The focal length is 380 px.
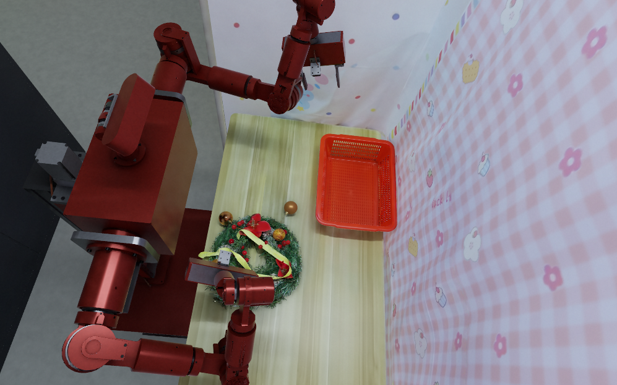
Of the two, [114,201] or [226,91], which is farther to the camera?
[226,91]

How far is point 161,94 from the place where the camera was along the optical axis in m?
0.905

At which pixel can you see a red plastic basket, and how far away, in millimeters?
(346, 204), 1368 millimeters

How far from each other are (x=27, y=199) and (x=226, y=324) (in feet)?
3.923

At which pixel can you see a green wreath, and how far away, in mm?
[229, 233], 1243 mm

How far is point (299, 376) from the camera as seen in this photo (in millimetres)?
1114

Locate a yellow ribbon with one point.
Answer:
[281, 257]

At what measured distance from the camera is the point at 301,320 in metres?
1.182

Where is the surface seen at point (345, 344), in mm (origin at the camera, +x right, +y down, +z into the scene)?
(112, 466, 1166)

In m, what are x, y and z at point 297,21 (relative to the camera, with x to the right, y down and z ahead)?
(-0.025, -0.401, 0.886)

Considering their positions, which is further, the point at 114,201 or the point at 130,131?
the point at 114,201

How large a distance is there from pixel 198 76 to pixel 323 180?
54.0 cm

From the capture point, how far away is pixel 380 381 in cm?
113.3

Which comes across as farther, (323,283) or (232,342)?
(323,283)

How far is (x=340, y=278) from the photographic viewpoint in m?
1.253

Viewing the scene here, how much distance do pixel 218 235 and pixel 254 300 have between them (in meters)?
0.554

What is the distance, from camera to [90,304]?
71.6cm

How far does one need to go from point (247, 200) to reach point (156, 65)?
528 mm

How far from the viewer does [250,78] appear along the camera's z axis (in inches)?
41.30

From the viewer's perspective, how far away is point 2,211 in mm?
1543
